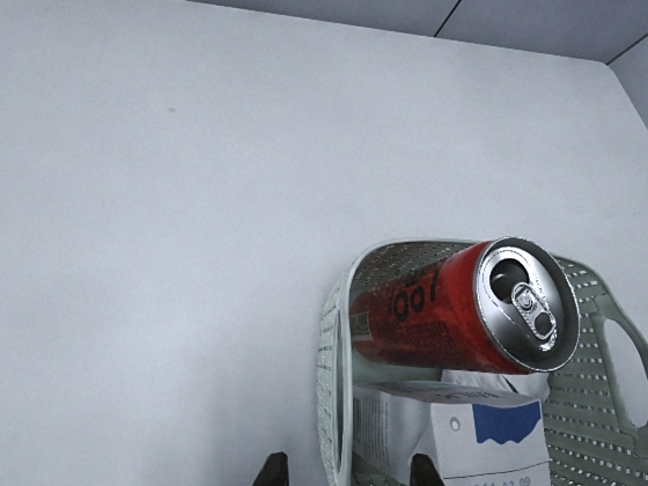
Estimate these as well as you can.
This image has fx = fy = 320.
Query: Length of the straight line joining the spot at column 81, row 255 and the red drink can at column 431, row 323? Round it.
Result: The distance is about 9 inches.
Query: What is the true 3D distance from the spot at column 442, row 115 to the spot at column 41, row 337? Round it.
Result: Estimated: 16 inches.
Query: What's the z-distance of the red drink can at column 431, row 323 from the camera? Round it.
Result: About 6 inches from the camera.
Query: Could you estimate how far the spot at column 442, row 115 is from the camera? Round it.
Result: Estimated at 14 inches.
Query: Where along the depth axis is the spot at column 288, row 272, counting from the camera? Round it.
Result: The spot at column 288, row 272 sits about 10 inches away.
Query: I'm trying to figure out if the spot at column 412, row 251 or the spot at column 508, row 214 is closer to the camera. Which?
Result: The spot at column 412, row 251, it seems.
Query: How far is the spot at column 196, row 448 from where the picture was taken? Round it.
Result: About 8 inches.
